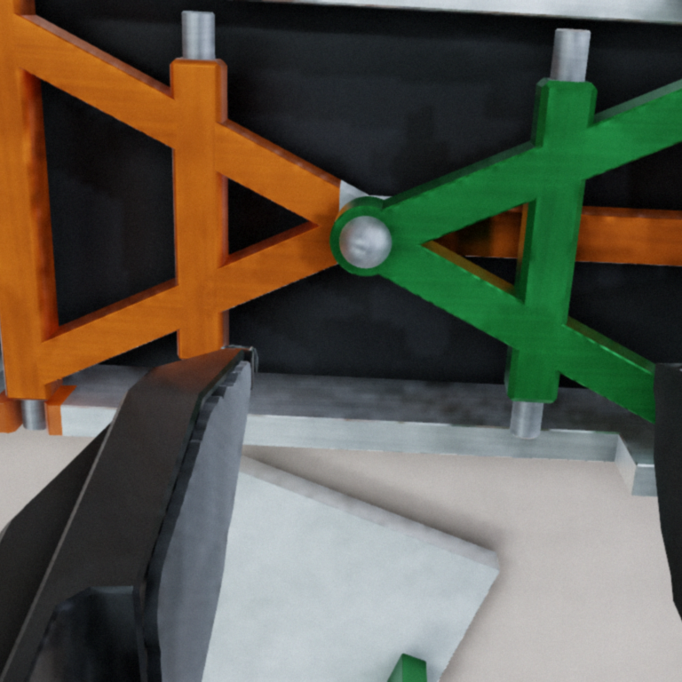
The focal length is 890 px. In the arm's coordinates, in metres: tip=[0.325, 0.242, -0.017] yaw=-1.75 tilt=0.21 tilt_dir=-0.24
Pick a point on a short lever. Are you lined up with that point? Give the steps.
Short lever: pixel (529, 179)
Where the gripper would land: (437, 265)
Error right in the image ≈ 0.009 m
Error up in the image ≈ 0.022 m
Image right, in the arm's axes = (cos(yaw), sin(yaw)) = (cos(-1.75), sin(-1.75)) = (-0.178, -0.984)
Image up, in the arm's axes = (-sin(yaw), cos(yaw)) = (0.984, -0.178)
Move = error right * image right + error up * image up = 0.009 * (-0.178, -0.984) + 0.022 * (0.984, -0.178) = (0.020, -0.013) m
Target = tip + move = (0.325, 0.242) + (0.020, -0.013) = (0.345, 0.229) m
Distance to move = sqrt(0.020^2 + (-0.013)^2) = 0.024 m
Lined up (within 0.02 m)? 0.024 >= 0.02, so no
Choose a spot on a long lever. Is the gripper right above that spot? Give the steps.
Long lever: pixel (15, 233)
Where the gripper would land: (437, 265)
Error right in the image ≈ -0.071 m
Error up in the image ≈ 0.006 m
Image right, in the arm's axes = (cos(yaw), sin(yaw)) = (cos(-1.75), sin(-1.75)) = (-0.178, -0.984)
Image up, in the arm's axes = (-sin(yaw), cos(yaw)) = (0.984, -0.178)
Move = error right * image right + error up * image up = -0.071 * (-0.178, -0.984) + 0.006 * (0.984, -0.178) = (0.019, 0.069) m
Target = tip + move = (0.325, 0.242) + (0.019, 0.069) = (0.344, 0.311) m
Distance to move = sqrt(0.019^2 + 0.069^2) = 0.072 m
Lined up (within 0.02 m)? 0.072 >= 0.02, so no
